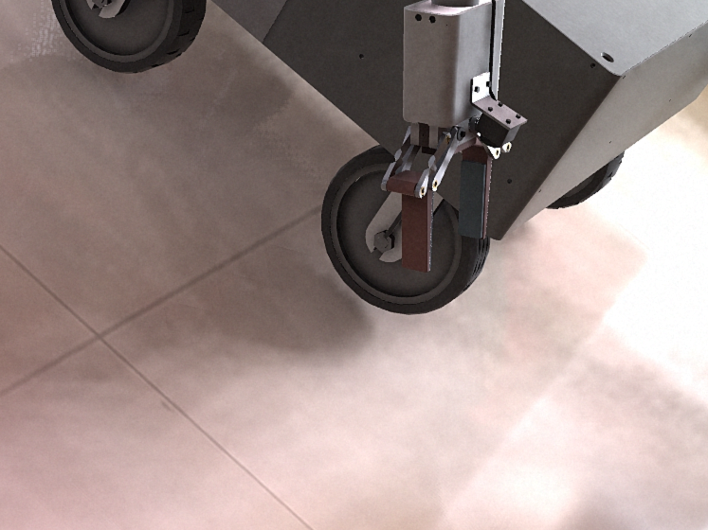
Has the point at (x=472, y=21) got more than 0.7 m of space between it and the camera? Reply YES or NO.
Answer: YES
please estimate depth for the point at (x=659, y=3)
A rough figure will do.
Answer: About 1.7 m.
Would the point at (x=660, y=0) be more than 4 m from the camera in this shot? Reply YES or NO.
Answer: NO
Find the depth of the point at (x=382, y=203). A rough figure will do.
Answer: About 1.7 m.
